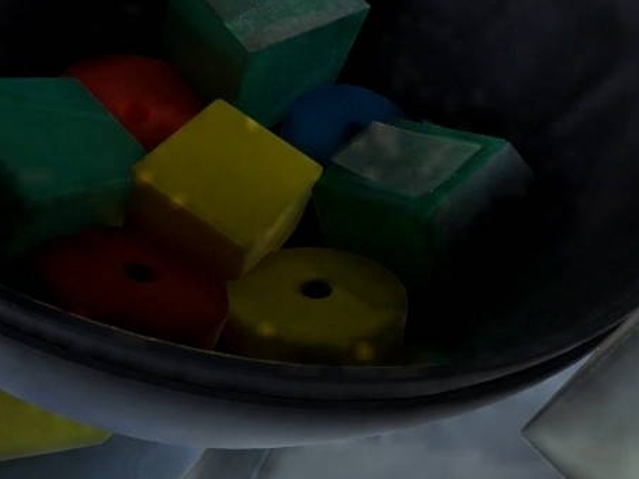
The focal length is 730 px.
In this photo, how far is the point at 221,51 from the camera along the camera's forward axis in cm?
15.4

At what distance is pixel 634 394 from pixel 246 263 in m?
0.080

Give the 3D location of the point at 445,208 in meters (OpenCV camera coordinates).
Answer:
(0.024, -0.006, 0.137)

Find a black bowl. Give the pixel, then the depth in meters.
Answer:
(219, 426), 0.084 meters

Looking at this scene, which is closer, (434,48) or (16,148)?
(16,148)

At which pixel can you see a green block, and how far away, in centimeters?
[28,135], 12.4 centimeters

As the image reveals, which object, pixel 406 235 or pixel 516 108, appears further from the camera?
pixel 516 108

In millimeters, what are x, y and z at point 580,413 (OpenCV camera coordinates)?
(29, 19, 80)

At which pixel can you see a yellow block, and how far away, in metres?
[254, 186], 0.142 metres

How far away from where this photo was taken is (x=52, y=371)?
77mm

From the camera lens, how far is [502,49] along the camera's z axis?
0.611 feet

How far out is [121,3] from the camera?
18.6 centimetres

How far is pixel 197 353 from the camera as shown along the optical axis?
2.92 inches

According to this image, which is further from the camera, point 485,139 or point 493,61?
point 493,61

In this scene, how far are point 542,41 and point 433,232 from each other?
0.233 feet

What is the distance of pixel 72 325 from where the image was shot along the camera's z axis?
0.072 meters

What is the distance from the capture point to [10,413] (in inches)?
6.19

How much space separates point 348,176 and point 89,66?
64 mm

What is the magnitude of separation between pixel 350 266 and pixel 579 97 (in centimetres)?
6.8

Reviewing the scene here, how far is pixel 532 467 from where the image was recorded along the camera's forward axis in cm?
16.3
